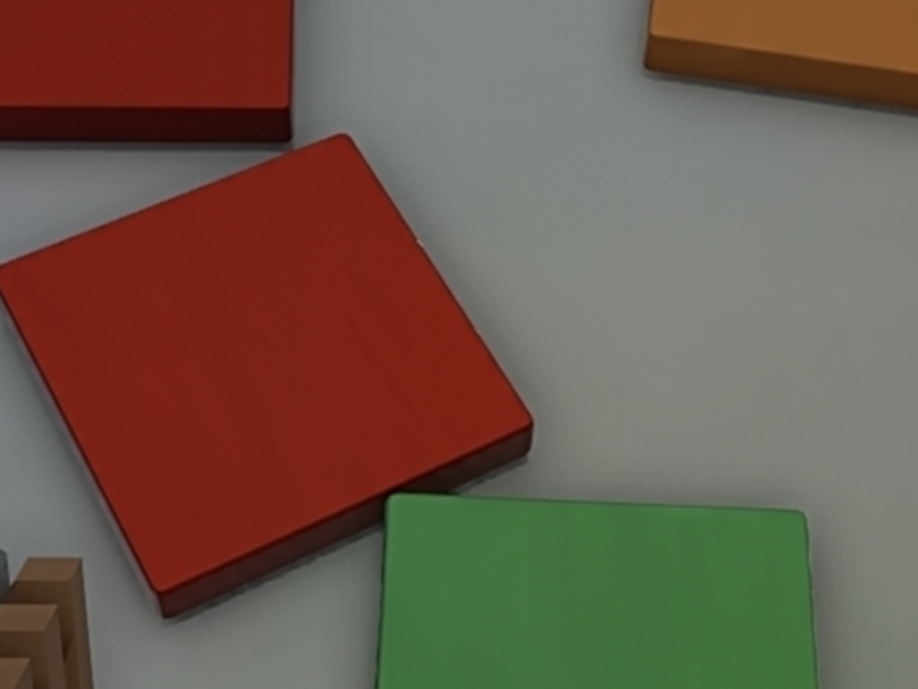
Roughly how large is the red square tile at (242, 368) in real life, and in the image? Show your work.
Real size ≈ 2.5 cm
Edge pixels: (71, 448), (441, 277)
Size in the image = sqrt((441 - 71)^2 + (448 - 277)^2) = 408 px
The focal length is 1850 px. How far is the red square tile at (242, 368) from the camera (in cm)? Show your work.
Distance = focal length * real size / size in the image = 1850 * 2.5 / 408 = 11.3 cm
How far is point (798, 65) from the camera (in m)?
0.127
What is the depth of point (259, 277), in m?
0.115
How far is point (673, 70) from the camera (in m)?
0.129
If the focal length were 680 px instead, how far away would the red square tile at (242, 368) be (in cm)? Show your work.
Distance = focal length * real size / size in the image = 680 * 2.5 / 408 = 4.2 cm
